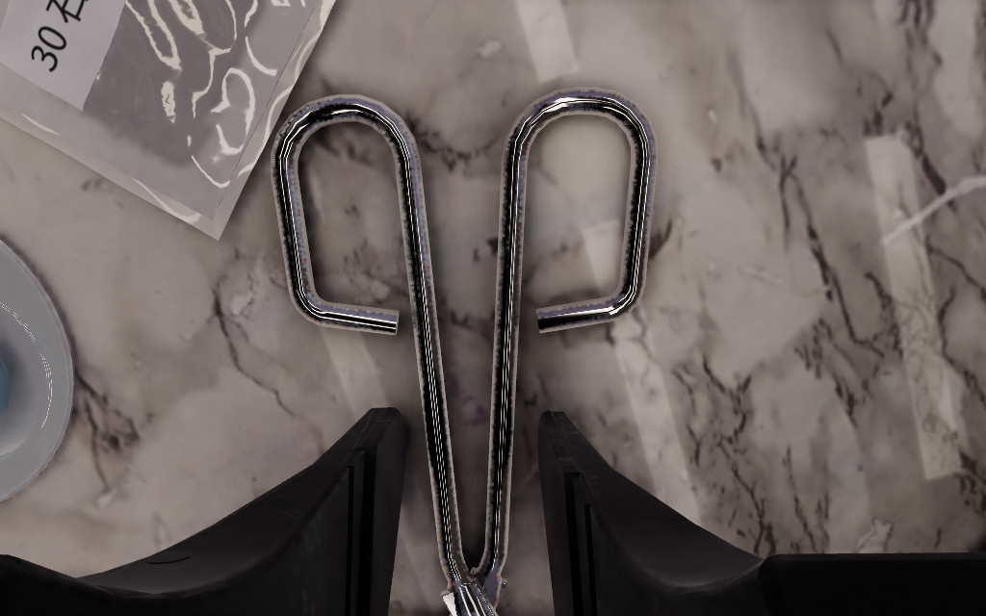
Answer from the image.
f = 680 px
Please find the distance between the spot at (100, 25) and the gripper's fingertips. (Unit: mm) The gap is 102 mm.
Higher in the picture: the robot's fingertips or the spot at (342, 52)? In the picture, the spot at (342, 52) appears higher than the robot's fingertips.
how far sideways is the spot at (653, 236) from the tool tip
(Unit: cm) 3.9 cm to the right.
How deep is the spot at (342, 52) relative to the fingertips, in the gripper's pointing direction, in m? The spot at (342, 52): 0.048 m.
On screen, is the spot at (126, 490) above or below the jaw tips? The spot at (126, 490) appears below the jaw tips in the photo.
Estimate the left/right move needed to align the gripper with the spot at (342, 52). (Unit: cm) Close to 2.5 cm to the left.
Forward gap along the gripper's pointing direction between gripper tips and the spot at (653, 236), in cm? Approximately 2.7 cm.
